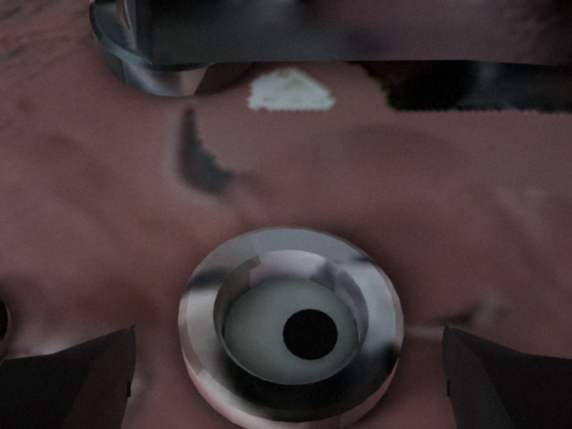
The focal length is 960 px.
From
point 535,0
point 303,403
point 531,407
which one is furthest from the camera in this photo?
point 535,0

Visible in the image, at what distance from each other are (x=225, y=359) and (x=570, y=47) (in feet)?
0.325

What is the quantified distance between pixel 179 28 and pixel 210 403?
71mm

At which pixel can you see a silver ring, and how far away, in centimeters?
(305,321), 17.5 centimeters

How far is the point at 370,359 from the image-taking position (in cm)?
16.2

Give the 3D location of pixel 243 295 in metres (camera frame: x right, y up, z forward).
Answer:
(-0.008, -0.015, 0.179)

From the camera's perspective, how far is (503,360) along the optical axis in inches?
5.00

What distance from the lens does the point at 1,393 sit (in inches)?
4.54

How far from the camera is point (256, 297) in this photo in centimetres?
17.8

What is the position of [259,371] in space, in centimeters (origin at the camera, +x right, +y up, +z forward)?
(-0.5, -2.8, 17.1)

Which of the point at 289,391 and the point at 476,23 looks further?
the point at 476,23

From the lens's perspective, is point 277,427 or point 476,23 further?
point 476,23

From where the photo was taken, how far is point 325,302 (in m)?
0.178

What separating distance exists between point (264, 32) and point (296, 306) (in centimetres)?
5.4

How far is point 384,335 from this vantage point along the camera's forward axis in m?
0.165

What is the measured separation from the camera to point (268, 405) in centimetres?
15.8

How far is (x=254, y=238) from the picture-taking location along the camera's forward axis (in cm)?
17.5

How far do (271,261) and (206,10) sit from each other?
0.049 metres
